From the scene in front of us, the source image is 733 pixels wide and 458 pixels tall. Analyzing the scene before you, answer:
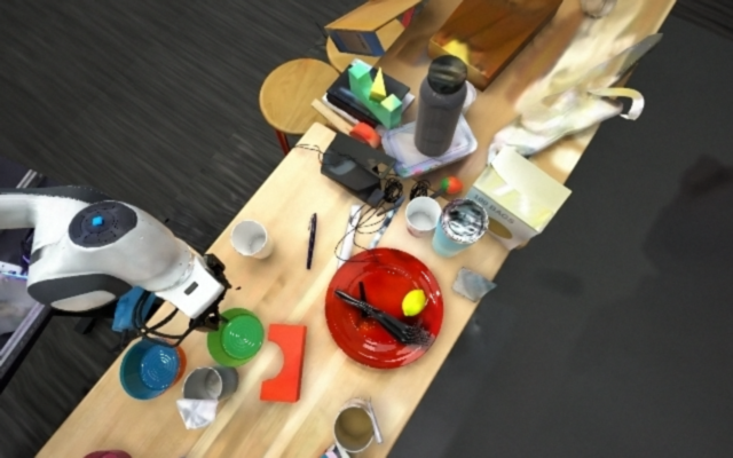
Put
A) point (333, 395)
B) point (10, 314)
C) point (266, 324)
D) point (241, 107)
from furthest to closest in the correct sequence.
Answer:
point (241, 107) > point (10, 314) > point (266, 324) > point (333, 395)

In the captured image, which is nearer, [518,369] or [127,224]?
[127,224]

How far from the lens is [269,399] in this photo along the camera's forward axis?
27.59 inches

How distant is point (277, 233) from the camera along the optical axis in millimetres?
841

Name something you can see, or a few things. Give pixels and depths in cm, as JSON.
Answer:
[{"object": "dark gray water bottle", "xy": [440, 103], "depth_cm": 62.7}, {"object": "cream bag", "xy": [550, 125], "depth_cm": 85.0}, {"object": "green block", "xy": [385, 109], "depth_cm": 78.6}, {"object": "red plate", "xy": [349, 326], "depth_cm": 76.4}]

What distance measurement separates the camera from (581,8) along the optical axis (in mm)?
1004

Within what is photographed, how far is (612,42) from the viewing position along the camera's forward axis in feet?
3.168

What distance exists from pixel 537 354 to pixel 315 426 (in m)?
1.349

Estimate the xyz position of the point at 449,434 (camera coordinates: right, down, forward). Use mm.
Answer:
(383, 948, 1592)

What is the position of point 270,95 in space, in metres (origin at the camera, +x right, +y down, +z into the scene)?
(-0.368, -0.513, 1.328)

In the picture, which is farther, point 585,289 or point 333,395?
point 585,289

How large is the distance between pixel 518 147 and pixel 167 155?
1.982m

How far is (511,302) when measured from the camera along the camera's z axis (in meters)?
1.740

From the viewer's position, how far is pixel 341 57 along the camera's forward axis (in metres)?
1.363

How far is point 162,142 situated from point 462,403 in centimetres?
219.9

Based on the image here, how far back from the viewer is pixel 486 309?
173.6 centimetres

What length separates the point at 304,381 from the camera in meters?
0.742

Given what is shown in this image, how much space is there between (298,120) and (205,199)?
0.924m
